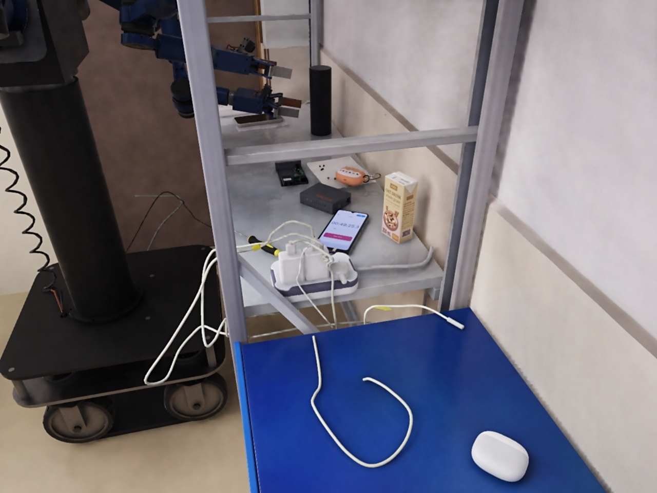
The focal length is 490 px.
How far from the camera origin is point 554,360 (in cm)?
65.6

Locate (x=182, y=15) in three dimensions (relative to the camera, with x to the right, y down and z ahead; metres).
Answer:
(-0.155, -0.247, 0.528)

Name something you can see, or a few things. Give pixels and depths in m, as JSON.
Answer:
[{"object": "tall black cylinder", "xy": [319, 107], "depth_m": 1.465}, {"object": "yellow drink carton", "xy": [397, 191], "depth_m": 0.950}, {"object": "white earphone case", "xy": [496, 459], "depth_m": 0.584}]

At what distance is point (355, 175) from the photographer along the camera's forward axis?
3.932 feet

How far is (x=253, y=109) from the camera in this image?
134.8 cm

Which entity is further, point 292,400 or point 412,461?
point 292,400

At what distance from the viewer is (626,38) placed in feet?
1.62

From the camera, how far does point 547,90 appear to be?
2.029 ft

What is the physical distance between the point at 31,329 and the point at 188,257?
46.5 cm

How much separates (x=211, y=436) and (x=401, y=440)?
3.182 ft

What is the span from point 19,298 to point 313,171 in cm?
145.0

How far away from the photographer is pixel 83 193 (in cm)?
112.5

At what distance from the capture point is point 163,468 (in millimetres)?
1359

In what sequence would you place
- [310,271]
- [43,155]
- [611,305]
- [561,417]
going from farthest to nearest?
1. [43,155]
2. [310,271]
3. [561,417]
4. [611,305]

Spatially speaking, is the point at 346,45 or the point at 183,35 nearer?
the point at 183,35

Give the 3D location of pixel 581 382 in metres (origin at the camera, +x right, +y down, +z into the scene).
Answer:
(0.312, 0.167, 0.608)

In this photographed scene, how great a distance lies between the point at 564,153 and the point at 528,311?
0.23 metres

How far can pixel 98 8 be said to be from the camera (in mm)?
1699
